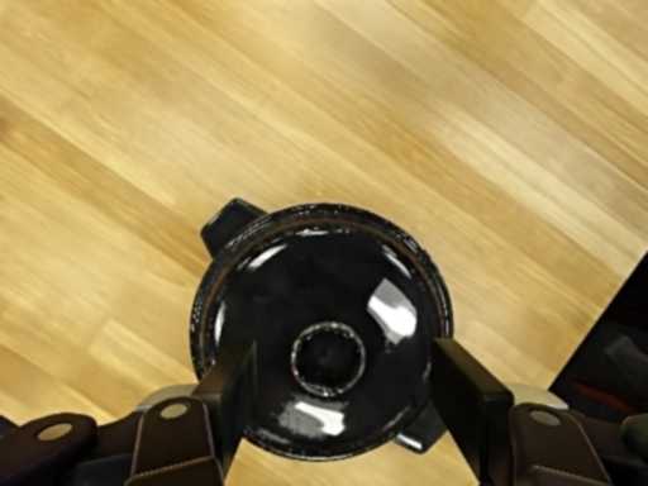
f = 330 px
**quick check: point <289, 323> or point <100, 406> closer to cam?**
Point <289, 323>

**Range to point <373, 3>?**
8.4 inches

**Next, the distance between point <100, 406> and point <436, 446>.**
8.9 inches

**Tell me if point <504, 370> is beyond 5 inches from the camera. (Y/N)**
Y

